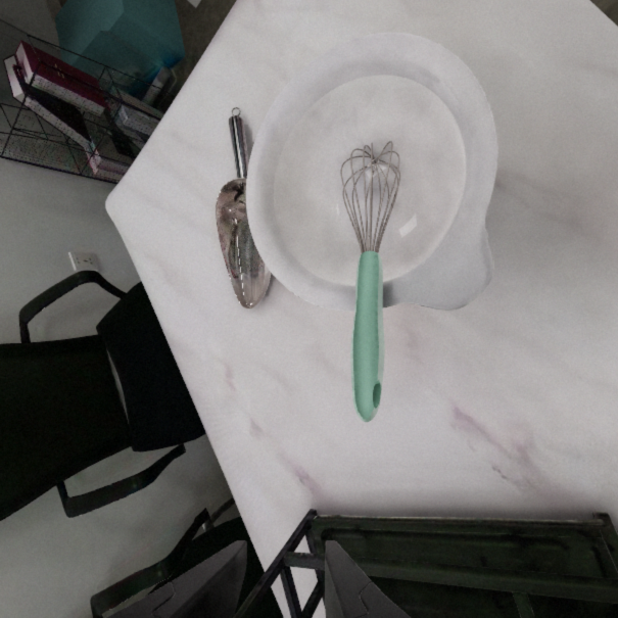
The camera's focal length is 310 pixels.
Q1. Determine the lateral and vertical displacement of the end effector required to align it with the whisk at (365,366) in the gripper's frame.
a: 39 mm to the right, 56 mm down b: 39 mm to the right, 56 mm up c: 39 mm to the left, 56 mm up d: 39 mm to the left, 56 mm down
A1. b

Q2. How far is the whisk at (365,366) beyond where the jaws currently end, along the gripper axis?
a: 72 mm b: 152 mm c: 34 mm d: 322 mm
A2. a

Q3. Work out how the tool tip must move in its own frame to touch the point at (449,46).
a: 148 mm to the left, 374 mm down, 190 mm forward b: 148 mm to the right, 374 mm up, 190 mm forward c: 148 mm to the right, 374 mm down, 190 mm forward d: 148 mm to the left, 374 mm up, 190 mm forward
A3. b

Q4. the 3d offset from hand to the point at (548,295) in hand frame
a: 231 mm to the right, 106 mm up, 178 mm forward b: 231 mm to the left, 106 mm up, 178 mm forward c: 231 mm to the right, 106 mm down, 178 mm forward d: 231 mm to the left, 106 mm down, 178 mm forward
A4. a

